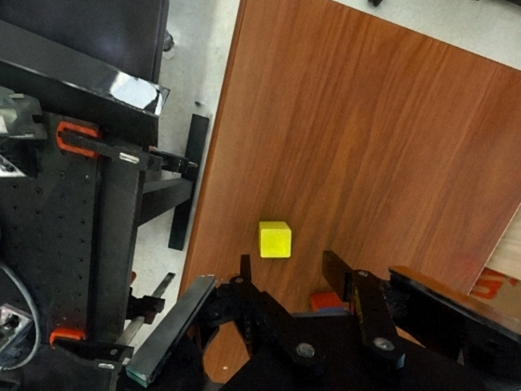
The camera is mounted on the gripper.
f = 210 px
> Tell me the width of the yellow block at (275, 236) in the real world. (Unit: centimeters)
The yellow block at (275, 236) measures 3.1 cm across.
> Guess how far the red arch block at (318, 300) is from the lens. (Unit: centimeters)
The depth of the red arch block at (318, 300) is 22.9 cm.
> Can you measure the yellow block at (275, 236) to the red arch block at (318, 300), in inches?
From the yellow block at (275, 236) to the red arch block at (318, 300) it is 3.9 in.
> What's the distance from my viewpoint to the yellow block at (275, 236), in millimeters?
Along the camera's viewing axis, the yellow block at (275, 236) is 193 mm out.
